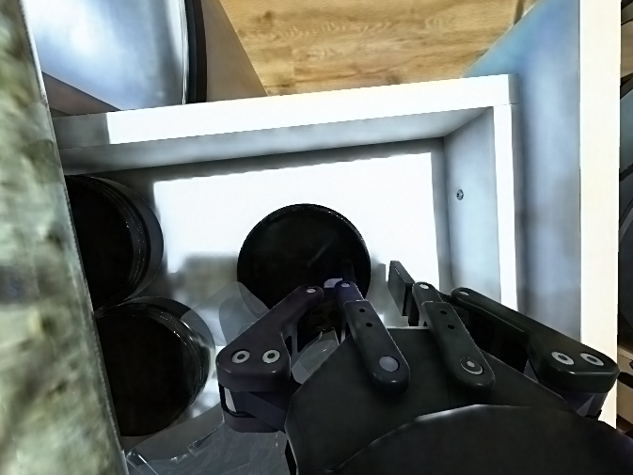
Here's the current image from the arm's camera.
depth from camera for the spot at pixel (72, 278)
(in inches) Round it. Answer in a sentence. The depth is 4 inches.
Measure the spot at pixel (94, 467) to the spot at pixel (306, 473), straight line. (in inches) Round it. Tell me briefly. Somewhere around 4 inches.
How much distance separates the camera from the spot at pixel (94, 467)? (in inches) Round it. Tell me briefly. Depth: 4 inches.
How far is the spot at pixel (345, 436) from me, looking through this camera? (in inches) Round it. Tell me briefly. Estimated at 2 inches.
